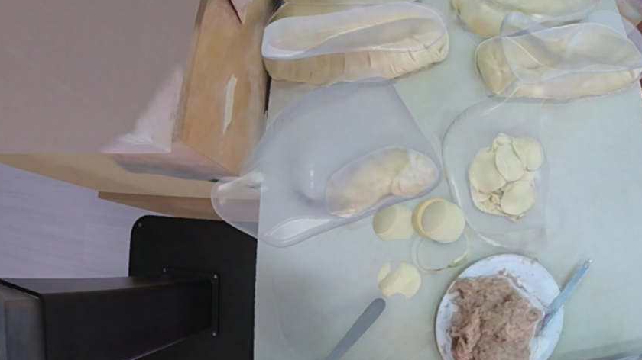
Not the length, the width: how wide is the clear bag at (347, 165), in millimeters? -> About 215 mm
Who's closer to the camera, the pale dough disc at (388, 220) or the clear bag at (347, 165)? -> The clear bag
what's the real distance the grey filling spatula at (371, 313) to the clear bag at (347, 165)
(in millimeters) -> About 233 mm
